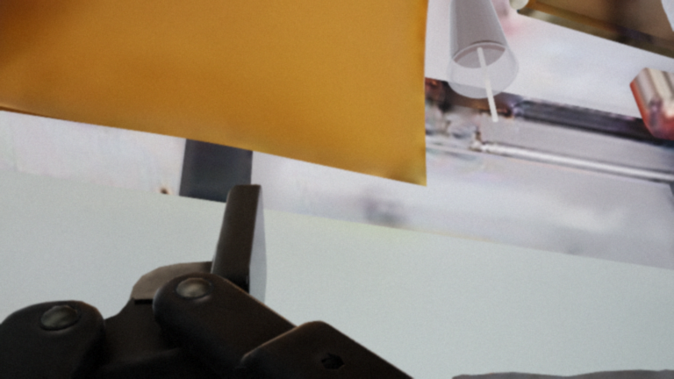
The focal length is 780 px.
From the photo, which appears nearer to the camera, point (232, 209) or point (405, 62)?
point (232, 209)

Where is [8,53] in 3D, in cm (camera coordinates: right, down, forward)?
(-28.5, -11.8, 67.8)

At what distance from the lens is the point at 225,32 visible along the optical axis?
2.236 ft

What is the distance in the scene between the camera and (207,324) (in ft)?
0.342

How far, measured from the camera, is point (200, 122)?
696 mm

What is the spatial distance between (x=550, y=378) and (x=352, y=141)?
2.054 feet

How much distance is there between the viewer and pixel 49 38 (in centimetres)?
67.6

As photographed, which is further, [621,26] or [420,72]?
[621,26]

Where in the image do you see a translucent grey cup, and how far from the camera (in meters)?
(474, 19), 1.054 meters

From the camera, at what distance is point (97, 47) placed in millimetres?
669

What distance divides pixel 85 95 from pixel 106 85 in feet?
0.067

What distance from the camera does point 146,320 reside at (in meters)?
0.116

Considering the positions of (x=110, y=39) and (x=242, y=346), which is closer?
(x=242, y=346)

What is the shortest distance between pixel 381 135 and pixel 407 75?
0.061 meters

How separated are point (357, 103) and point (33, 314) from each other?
61.6 cm

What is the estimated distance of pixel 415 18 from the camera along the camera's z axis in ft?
2.379

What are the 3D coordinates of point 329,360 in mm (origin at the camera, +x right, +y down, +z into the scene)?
(-1, 20, 91)

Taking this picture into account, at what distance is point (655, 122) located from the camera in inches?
48.40
